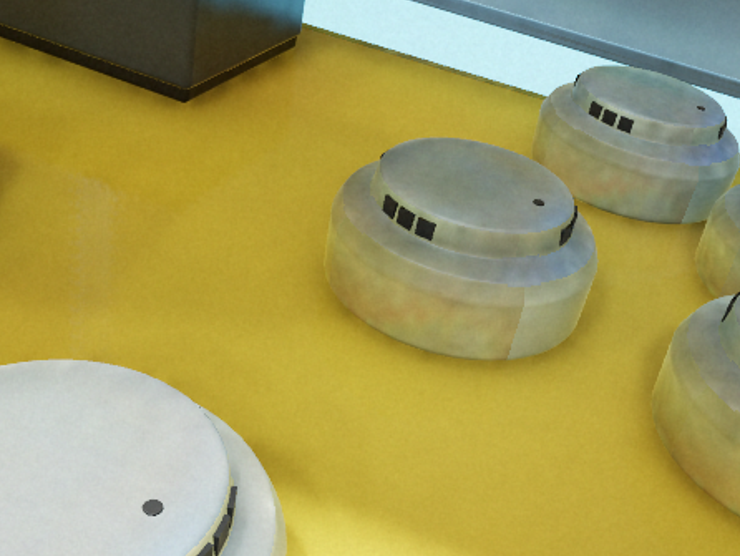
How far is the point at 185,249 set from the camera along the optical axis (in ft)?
1.170

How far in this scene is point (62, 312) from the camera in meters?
0.314

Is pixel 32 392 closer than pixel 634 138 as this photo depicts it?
Yes

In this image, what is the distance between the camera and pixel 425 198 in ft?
1.063

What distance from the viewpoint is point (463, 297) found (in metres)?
0.312

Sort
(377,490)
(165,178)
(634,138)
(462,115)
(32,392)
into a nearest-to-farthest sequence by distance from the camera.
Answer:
(32,392), (377,490), (165,178), (634,138), (462,115)

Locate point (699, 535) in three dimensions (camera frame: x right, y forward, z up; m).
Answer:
(0.093, 0.275, -0.073)

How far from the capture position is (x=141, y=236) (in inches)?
14.14

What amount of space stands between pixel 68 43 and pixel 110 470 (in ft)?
1.040

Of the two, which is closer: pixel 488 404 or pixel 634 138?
pixel 488 404

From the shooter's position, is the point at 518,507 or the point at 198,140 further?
the point at 198,140

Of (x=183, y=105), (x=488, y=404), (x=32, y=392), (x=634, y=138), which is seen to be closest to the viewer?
(x=32, y=392)

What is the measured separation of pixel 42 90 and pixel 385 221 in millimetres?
200

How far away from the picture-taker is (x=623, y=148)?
42.6 centimetres

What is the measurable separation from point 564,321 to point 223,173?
0.158 m

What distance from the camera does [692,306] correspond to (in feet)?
1.257

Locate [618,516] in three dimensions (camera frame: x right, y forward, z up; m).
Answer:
(0.070, 0.276, -0.067)

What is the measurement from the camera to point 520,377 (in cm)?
32.5

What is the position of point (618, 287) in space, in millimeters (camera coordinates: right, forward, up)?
(97, 385, -4)

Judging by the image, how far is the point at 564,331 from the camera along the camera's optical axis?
0.338 meters

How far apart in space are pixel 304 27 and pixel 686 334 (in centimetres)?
34.5

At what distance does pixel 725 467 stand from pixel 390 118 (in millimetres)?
263

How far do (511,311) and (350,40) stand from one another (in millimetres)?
301
